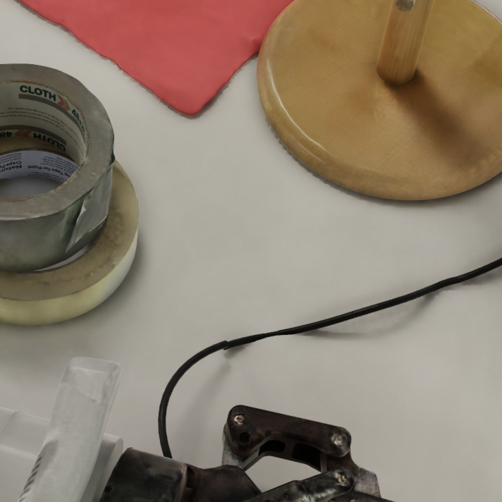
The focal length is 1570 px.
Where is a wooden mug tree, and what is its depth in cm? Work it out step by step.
Pixel: (384, 43)
Edges: (260, 48), (480, 2)
Size in pixels = sqrt((480 - 260)**2 + (48 - 2)**2) = 225 px
Physical size ~ 14.1 cm
Depth = focal length * physical size / size in pixels = 1570 * 14.1 / 225 = 98.4 cm
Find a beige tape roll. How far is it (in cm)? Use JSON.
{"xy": [117, 254], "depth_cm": 83.1}
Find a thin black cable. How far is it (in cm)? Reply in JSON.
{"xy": [462, 277], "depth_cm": 85.4}
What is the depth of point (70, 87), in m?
0.834
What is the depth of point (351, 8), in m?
0.955
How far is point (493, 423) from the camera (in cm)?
80.7
